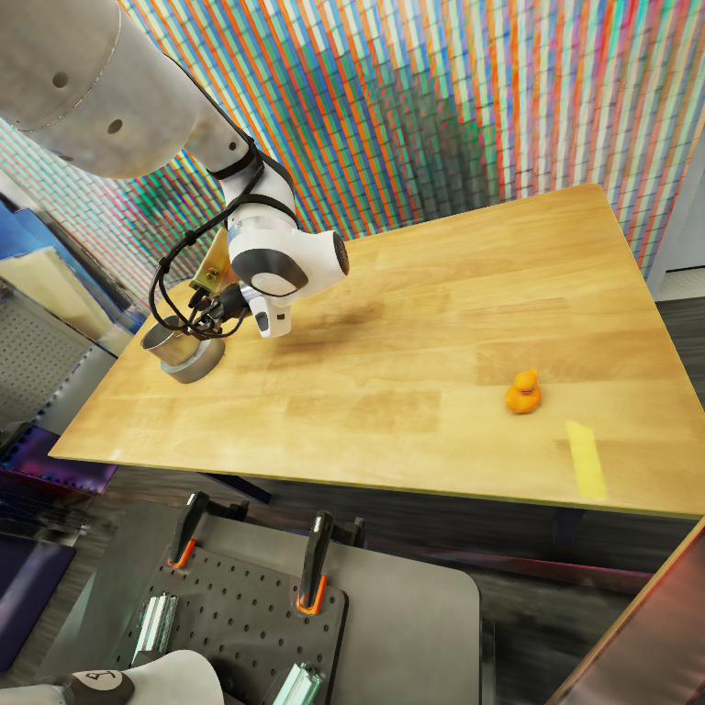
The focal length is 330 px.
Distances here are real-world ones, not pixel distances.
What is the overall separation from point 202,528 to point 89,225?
133.4cm

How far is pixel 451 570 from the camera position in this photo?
1.190ft

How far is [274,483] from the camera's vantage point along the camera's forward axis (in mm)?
1367

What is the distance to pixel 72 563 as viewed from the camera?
1515mm

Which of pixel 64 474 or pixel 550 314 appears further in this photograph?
pixel 64 474

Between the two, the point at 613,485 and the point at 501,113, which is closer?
the point at 613,485

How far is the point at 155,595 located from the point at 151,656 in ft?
0.331

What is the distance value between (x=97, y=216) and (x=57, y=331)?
0.855 meters

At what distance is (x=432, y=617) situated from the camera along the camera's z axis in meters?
0.345

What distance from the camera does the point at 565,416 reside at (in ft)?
1.334

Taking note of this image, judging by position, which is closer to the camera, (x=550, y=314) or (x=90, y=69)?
(x=90, y=69)

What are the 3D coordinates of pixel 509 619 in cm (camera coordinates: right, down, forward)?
(40.2, 68.5, 85.6)

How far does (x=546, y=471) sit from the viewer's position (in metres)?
0.379

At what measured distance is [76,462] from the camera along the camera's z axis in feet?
5.329

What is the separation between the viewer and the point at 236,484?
117.3cm

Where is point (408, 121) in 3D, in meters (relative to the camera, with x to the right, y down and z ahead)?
(0.140, -0.573, 0.826)

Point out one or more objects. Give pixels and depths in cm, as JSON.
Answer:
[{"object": "orange toy", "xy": [524, 396], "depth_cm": 41.6}]

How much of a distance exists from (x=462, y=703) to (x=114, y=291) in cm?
194.7
